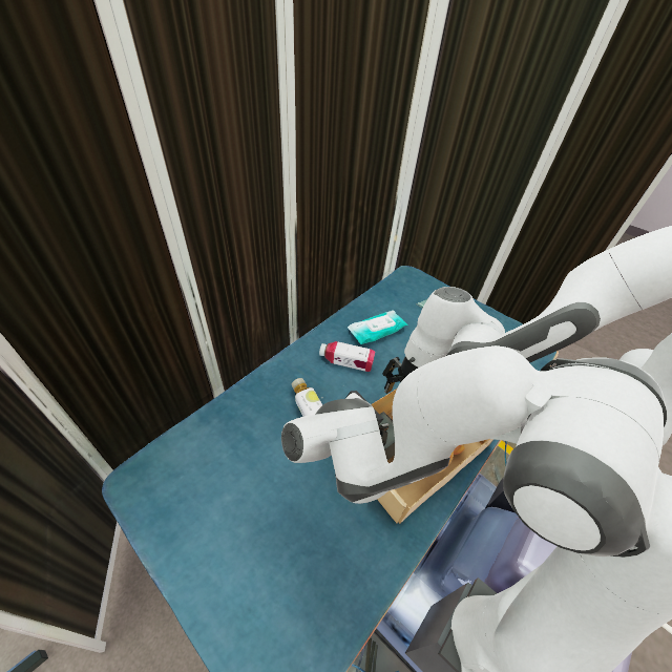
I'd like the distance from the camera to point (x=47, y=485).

Looks like 106 cm.

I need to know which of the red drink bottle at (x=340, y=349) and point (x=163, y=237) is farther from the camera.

The red drink bottle at (x=340, y=349) is farther.

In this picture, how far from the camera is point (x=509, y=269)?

About 203 cm from the camera.

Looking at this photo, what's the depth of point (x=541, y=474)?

About 31 cm from the camera.

